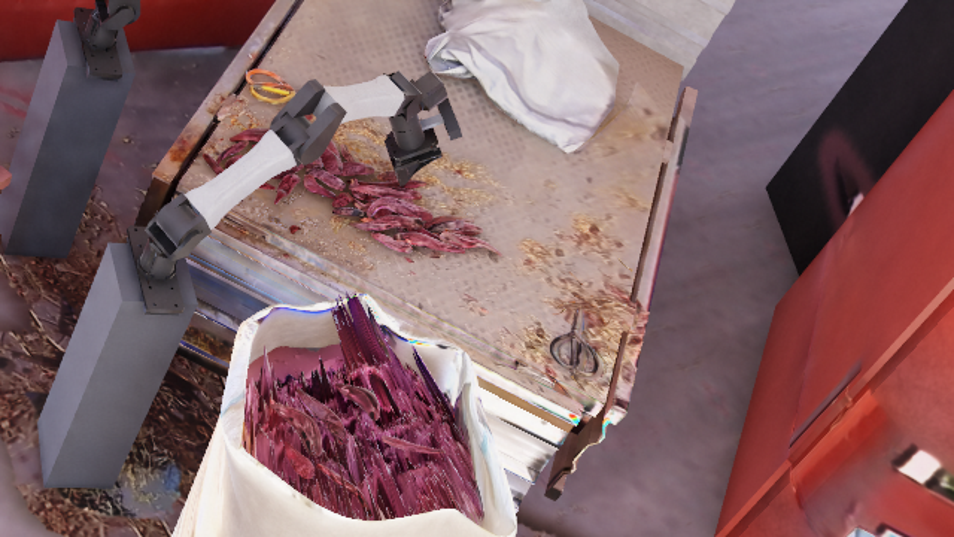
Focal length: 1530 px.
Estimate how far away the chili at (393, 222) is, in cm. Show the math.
Physical span ≈ 15.5 cm
Edge pixels: (349, 224), (423, 221)
Apparent span = √((423 − 349)² + (224 − 221)²) = 74 px
Distance = focal length × physical span / apparent span = 1530 × 15.5 / 74 = 320.5 cm
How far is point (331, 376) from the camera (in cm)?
275.8
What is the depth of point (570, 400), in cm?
302.7
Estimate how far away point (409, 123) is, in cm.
297.2
